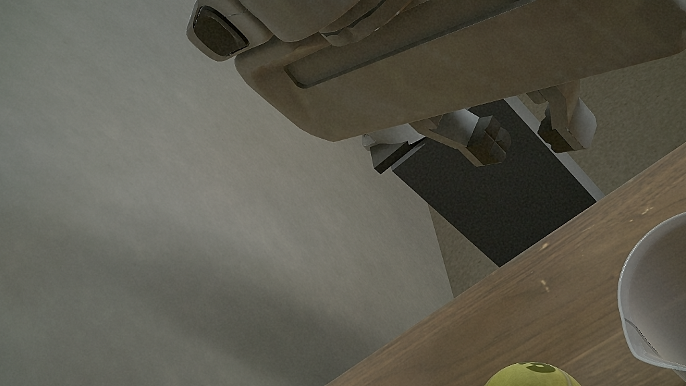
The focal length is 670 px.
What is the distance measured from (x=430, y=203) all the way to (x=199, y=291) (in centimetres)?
47.0

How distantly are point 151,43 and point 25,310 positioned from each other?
2.733 feet

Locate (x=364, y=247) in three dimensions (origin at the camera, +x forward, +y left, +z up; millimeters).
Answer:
(1639, -54, -134)

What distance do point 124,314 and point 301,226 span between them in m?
0.591

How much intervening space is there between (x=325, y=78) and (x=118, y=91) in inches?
41.40

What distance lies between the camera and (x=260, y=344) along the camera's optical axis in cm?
109.5

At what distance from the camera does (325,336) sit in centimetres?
125.3

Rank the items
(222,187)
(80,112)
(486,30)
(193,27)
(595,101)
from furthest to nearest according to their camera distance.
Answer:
(595,101) > (222,187) > (80,112) > (193,27) > (486,30)

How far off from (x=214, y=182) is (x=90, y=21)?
16.48 inches

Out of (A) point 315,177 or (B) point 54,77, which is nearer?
(B) point 54,77

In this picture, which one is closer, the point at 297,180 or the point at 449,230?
the point at 297,180

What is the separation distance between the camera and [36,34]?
46.53 inches

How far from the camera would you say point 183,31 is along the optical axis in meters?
1.657

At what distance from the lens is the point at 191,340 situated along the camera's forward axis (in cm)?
97.9

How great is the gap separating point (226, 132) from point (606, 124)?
1.054m

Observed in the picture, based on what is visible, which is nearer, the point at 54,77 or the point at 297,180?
the point at 54,77

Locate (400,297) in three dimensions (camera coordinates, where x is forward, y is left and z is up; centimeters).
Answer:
(160.6, -13.8, -25.3)

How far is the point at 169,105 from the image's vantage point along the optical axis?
1.372m

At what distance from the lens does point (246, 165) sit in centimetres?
145.2

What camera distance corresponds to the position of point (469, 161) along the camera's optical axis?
2.407 feet

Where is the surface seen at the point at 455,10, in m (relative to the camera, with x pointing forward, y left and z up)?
(0.235, -0.040, 0.064)

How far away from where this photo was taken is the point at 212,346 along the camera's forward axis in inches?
39.53

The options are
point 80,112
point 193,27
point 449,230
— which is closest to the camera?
point 193,27
